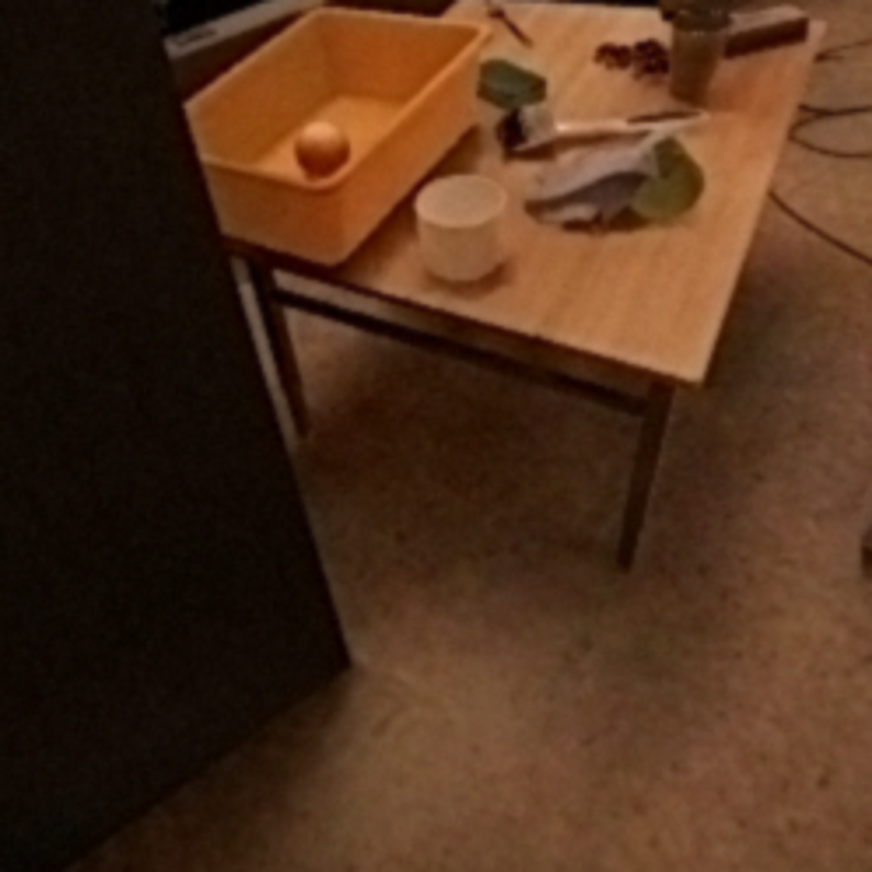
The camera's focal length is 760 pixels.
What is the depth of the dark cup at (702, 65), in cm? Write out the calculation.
True span: about 11.7 cm
Edge pixels: (702, 10), (702, 100)
Apparent span = 100 - 10 = 90 px
Distance = focal length * true span / apparent span = 760 * 11.7 / 90 = 98.8 cm
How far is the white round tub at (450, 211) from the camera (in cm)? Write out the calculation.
True span: about 12.0 cm
Edge pixels: (462, 175), (462, 280)
Apparent span = 280 - 175 = 105 px
Distance = focal length * true span / apparent span = 760 * 12.0 / 105 = 86.9 cm
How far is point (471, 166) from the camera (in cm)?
99.1
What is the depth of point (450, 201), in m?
0.86
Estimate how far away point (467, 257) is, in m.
0.80
